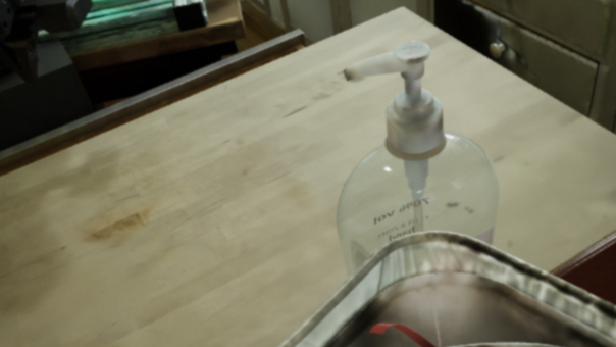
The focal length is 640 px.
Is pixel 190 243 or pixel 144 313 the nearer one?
pixel 144 313

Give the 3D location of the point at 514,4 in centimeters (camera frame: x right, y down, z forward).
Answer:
(39.9, -32.6, 122.9)

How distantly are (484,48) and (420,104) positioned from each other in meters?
1.116

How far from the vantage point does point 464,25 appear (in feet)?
4.595

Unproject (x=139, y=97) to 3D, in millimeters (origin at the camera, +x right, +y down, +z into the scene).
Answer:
(-234, -105, 881)

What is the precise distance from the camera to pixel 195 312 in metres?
0.550

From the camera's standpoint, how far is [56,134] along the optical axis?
84.3 centimetres

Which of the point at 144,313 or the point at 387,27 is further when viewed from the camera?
the point at 387,27

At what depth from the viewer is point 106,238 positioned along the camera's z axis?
24.96 inches

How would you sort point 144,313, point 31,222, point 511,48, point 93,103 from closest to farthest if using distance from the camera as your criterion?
point 144,313 → point 31,222 → point 93,103 → point 511,48

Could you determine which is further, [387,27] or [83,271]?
[387,27]

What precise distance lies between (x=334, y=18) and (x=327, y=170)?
1410 millimetres

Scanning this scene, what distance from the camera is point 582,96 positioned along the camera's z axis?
118.5cm

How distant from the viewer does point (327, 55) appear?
829mm

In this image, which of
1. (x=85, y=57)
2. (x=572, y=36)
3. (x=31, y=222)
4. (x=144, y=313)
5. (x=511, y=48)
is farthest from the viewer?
(x=511, y=48)

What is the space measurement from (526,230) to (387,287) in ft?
1.124

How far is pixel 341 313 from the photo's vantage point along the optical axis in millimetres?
259

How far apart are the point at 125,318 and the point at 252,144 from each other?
24.4 cm

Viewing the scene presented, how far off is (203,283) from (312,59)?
1.203 feet

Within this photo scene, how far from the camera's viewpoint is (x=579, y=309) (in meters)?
0.244

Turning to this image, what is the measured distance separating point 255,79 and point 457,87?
9.91 inches

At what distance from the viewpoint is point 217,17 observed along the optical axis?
3.156ft

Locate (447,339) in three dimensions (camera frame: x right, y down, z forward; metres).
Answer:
(0.060, 0.071, 0.273)
